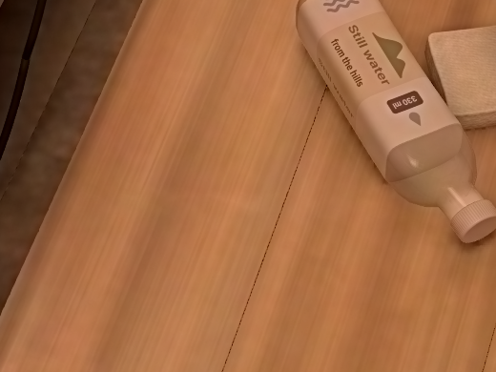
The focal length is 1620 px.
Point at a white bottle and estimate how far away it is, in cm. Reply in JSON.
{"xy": [406, 142], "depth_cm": 106.9}
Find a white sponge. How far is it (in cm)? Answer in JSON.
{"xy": [465, 73], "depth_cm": 114.1}
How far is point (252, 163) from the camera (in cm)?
111.1
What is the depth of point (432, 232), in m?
1.091
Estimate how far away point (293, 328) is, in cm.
104.3
